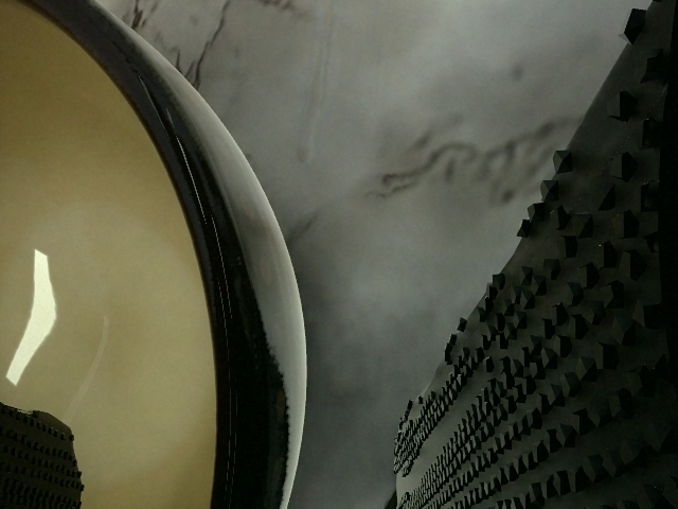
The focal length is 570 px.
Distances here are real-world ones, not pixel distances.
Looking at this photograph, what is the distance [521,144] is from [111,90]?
2.75 inches

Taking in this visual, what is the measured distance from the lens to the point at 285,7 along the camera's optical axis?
0.385 feet

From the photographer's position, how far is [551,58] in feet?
0.331

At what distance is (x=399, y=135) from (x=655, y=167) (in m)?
0.096

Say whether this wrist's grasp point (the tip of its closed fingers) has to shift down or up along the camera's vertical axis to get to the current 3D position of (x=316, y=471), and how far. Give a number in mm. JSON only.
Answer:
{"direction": "down", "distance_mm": 26}

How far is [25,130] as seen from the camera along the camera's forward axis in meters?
0.105

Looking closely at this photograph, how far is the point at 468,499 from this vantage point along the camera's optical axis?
0.036m

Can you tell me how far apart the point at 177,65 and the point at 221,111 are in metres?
0.016

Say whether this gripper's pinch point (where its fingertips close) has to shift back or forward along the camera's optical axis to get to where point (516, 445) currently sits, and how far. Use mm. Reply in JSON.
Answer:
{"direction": "back", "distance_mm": 44}

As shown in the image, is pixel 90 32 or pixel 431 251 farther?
pixel 431 251

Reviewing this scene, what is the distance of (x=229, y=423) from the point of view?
0.053 m

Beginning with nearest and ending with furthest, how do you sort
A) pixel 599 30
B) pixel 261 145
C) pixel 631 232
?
pixel 631 232, pixel 599 30, pixel 261 145

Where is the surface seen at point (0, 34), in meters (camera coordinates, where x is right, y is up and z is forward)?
(-0.049, 0.032, 0.082)

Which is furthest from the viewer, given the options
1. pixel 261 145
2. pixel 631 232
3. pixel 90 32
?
pixel 261 145

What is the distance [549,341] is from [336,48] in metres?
0.101

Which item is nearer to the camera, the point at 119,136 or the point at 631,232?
the point at 631,232

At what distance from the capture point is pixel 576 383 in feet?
0.068

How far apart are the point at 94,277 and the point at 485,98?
0.281 ft

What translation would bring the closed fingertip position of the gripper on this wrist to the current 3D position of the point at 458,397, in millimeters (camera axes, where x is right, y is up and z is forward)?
(22, 8, -32)

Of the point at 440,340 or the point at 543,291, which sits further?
the point at 440,340

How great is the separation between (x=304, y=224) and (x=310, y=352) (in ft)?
0.085

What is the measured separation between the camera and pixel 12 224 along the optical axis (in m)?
0.116

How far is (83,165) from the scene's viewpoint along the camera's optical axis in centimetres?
10.8

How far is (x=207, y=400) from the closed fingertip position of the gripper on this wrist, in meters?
0.035

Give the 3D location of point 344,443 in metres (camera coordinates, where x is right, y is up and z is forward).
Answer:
(0.001, -0.037, 0.112)

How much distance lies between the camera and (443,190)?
4.20 inches

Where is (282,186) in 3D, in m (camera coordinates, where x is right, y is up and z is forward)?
(-0.012, 0.014, 0.117)
